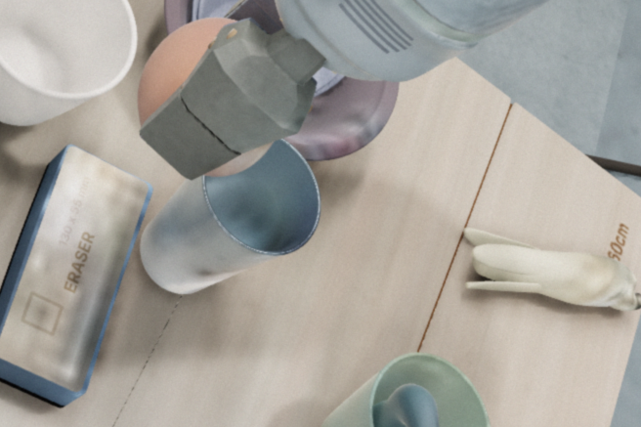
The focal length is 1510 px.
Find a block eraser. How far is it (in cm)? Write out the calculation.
Location: (57, 242)
Opposite edges: (24, 392), (106, 162)
Span in the image = √((106 - 24)² + (392 - 162)²) = 244 px
Actual span ≈ 13.4 cm
Depth = focal length × actual span / span in the image = 1510 × 13.4 / 244 = 82.9 cm
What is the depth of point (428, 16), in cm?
57.5
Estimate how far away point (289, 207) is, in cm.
82.7
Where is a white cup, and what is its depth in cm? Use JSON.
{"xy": [67, 49], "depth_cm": 88.4}
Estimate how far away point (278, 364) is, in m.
0.875
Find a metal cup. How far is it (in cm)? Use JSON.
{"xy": [187, 234], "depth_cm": 80.2}
